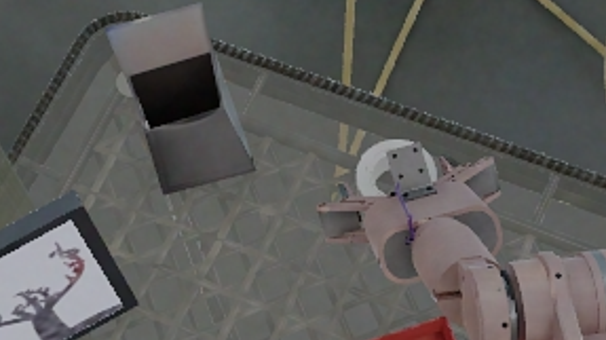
less depth (the spot at pixel x=110, y=20 vs the spot at pixel x=459, y=231) - The spot at pixel x=459, y=231.
less depth (the dark grey open box seen at x=172, y=77 vs the spot at pixel x=490, y=315) - The spot at pixel x=490, y=315.
less depth (the spot at pixel x=207, y=174 vs the spot at pixel x=404, y=269) - The spot at pixel x=404, y=269.
estimated 3D distance, the dark grey open box seen at x=172, y=77 to the spot at pixel x=459, y=231 - 34.9 cm.
